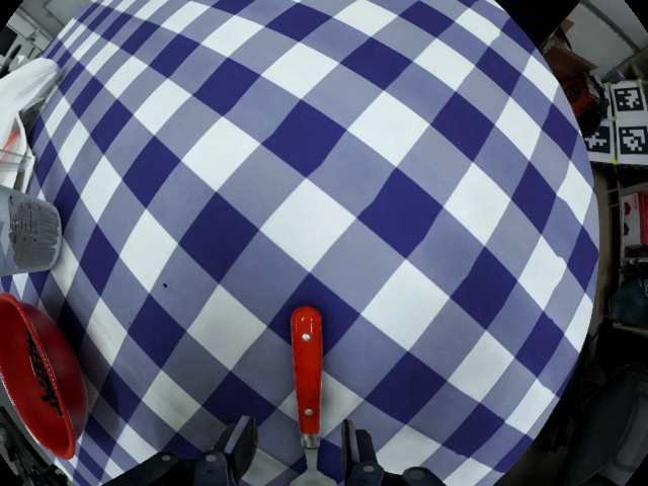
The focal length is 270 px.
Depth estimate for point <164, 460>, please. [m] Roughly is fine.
0.07
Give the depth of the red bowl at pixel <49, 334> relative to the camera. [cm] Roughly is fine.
12
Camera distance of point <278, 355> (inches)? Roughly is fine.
6
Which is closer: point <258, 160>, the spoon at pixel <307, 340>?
spoon at pixel <307, 340>
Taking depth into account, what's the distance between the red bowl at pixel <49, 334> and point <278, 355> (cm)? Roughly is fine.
19
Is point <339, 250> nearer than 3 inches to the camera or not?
No
